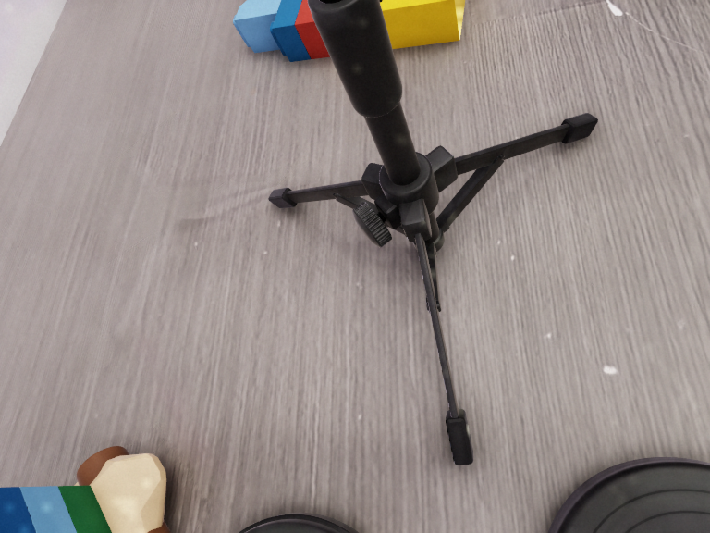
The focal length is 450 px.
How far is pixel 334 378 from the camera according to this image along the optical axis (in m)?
0.245

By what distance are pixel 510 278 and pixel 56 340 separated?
0.309 metres

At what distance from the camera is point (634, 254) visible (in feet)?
0.729

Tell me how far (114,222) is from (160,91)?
134 millimetres

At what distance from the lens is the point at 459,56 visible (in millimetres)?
310

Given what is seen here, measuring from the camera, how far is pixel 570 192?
0.245 m

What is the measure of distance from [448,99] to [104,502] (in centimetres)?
30.4

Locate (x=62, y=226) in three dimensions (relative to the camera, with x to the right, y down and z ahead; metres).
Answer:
(-0.240, -0.033, 0.370)

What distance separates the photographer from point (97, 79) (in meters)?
0.446

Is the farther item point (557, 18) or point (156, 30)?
point (156, 30)

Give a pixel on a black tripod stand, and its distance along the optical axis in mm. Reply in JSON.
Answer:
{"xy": [366, 38], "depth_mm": 125}

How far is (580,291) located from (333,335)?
0.131 metres

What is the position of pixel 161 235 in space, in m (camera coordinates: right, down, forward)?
(-0.142, -0.023, 0.330)

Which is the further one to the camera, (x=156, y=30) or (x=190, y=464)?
(x=156, y=30)

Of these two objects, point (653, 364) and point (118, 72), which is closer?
point (653, 364)

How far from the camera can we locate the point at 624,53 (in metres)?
0.271

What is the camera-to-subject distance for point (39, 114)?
453mm

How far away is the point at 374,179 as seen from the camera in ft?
0.668
